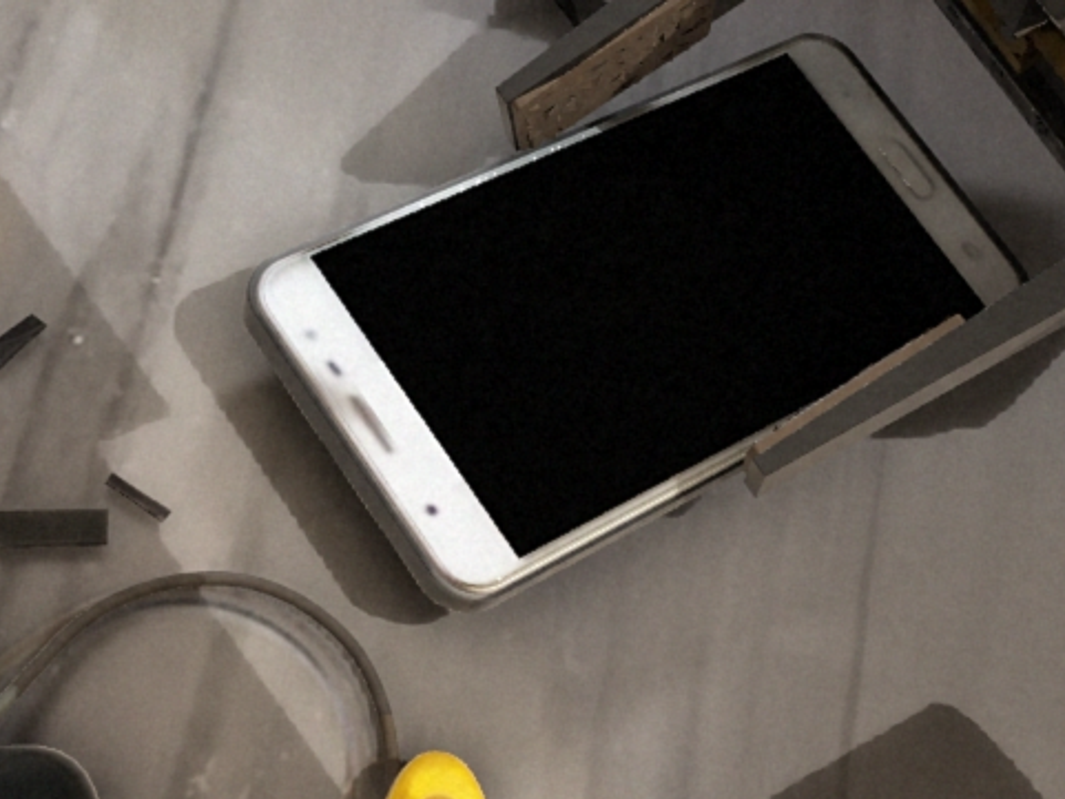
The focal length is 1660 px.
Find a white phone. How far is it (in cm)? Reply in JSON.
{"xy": [663, 275], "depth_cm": 33.4}
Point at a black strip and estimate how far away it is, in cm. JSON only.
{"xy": [21, 523], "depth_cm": 31.0}
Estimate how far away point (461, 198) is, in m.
0.330
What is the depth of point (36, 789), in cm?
27.3
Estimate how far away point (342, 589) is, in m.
0.321
